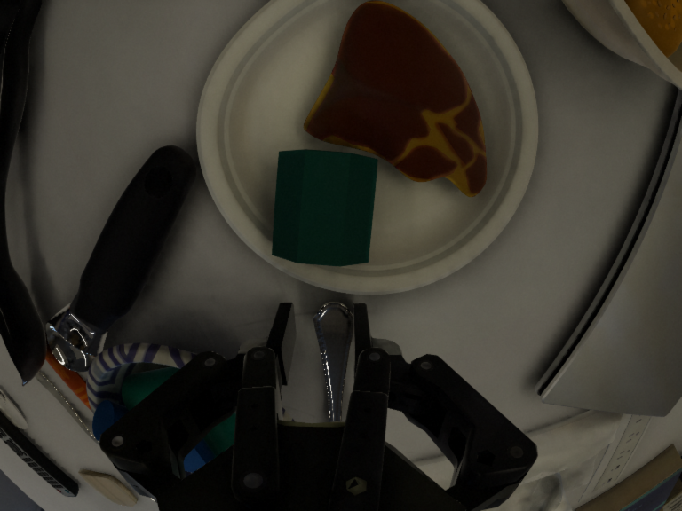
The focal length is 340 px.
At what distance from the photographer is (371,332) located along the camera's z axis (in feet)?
0.615

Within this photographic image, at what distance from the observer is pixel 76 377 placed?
0.676 feet

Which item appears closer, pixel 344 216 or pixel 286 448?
pixel 286 448

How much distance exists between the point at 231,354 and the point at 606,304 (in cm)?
23.0

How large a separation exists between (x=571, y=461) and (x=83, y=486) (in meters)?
0.567

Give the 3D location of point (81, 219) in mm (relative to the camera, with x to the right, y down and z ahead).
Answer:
(-152, -21, 161)

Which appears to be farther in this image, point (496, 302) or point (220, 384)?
point (496, 302)

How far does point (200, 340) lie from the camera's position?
0.625ft

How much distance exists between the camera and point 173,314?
0.184 metres

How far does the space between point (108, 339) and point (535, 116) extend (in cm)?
28.0

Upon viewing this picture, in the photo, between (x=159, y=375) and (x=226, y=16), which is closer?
(x=226, y=16)

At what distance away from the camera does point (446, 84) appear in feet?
0.402

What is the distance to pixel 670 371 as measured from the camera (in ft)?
0.621

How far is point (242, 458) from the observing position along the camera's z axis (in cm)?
7.7

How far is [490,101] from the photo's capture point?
13.6 centimetres

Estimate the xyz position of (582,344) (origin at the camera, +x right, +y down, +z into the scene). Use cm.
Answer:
(15.0, 5.5, 17.2)

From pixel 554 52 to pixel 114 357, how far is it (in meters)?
0.280
